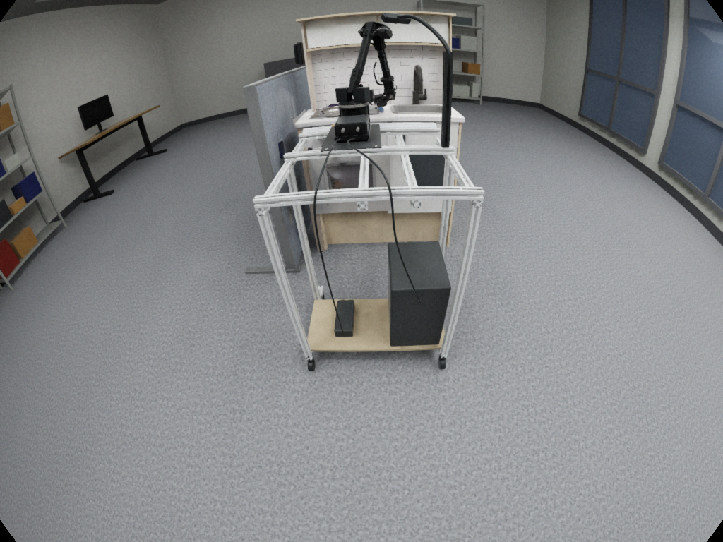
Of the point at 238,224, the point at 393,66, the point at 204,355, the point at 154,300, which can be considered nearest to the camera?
the point at 204,355

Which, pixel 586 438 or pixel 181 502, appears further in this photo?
pixel 586 438

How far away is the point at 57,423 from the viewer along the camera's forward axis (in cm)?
72.8

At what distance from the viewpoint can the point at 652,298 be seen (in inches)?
41.36

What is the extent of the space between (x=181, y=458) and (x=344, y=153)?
3.510 feet

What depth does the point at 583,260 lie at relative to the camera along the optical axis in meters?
1.309

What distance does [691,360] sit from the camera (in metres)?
0.748

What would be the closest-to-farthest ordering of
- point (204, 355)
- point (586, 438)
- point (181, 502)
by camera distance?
1. point (181, 502)
2. point (586, 438)
3. point (204, 355)

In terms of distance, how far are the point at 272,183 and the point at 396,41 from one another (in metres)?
0.883

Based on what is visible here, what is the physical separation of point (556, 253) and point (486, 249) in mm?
407

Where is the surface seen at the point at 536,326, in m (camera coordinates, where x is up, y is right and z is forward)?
(-0.219, 0.691, 1.046)

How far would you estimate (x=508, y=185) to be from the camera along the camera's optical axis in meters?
1.948

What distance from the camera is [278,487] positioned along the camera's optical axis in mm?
689

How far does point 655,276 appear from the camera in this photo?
116.0 centimetres

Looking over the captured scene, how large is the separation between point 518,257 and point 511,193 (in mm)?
735

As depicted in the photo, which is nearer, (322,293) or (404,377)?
(404,377)

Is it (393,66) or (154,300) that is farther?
(154,300)

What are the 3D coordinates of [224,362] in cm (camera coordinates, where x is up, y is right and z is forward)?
(-34.4, -51.3, 102.3)

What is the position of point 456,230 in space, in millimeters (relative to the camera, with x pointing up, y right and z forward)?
(217, 507, 1551)

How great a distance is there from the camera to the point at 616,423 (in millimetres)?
686

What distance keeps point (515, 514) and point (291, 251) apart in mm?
1286

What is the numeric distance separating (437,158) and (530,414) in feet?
3.318

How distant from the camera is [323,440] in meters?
0.802
